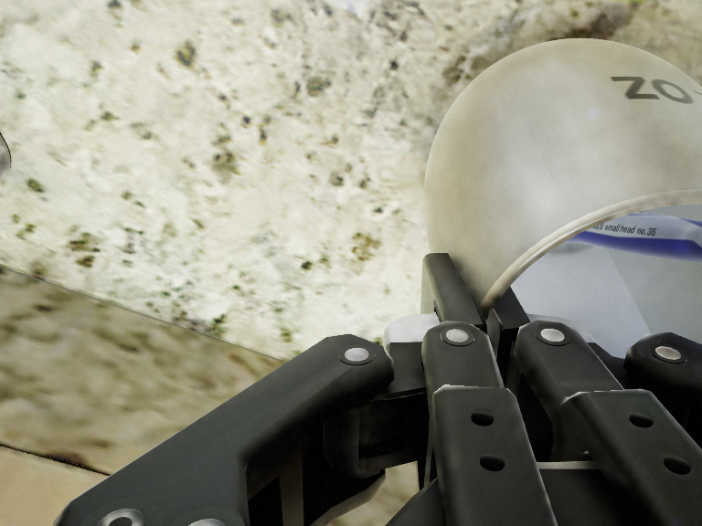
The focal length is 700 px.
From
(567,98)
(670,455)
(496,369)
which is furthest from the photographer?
(567,98)

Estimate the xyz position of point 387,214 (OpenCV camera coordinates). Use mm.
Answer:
(13, -18, 260)

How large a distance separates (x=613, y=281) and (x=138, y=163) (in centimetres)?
16.8

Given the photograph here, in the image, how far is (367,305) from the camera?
283 millimetres

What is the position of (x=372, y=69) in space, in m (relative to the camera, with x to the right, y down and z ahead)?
(0.007, -0.064, 0.230)

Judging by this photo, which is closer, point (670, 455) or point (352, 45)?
point (670, 455)

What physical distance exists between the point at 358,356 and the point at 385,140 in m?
0.142

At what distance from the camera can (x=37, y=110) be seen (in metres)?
0.238

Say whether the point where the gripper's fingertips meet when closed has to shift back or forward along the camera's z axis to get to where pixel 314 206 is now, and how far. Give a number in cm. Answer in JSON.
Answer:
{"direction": "forward", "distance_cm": 9.0}

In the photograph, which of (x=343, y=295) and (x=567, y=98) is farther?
(x=343, y=295)

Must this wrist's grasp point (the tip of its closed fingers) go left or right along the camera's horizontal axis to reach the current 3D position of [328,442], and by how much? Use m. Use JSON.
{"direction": "left", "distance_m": 0.029}

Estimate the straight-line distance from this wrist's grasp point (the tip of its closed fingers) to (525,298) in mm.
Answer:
69

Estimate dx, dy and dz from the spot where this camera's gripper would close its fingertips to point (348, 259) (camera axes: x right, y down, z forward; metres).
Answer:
(-0.026, -0.007, 0.102)

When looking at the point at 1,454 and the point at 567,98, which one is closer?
the point at 567,98

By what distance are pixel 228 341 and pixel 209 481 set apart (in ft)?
0.683

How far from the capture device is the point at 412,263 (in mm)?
272

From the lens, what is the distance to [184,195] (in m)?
0.256

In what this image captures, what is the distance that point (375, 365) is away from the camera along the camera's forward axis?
114mm

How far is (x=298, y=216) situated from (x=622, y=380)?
15.9 cm

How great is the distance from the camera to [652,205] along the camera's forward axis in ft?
0.406

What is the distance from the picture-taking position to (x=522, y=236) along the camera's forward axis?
135 mm

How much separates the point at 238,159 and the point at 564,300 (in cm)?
12.2

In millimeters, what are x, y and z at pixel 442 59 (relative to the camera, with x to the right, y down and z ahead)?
(30, -66, 229)

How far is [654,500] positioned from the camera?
8.1 centimetres

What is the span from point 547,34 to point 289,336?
152 mm

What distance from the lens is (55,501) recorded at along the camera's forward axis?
0.671 ft

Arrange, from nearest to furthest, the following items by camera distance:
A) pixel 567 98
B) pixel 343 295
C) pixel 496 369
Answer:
pixel 496 369, pixel 567 98, pixel 343 295
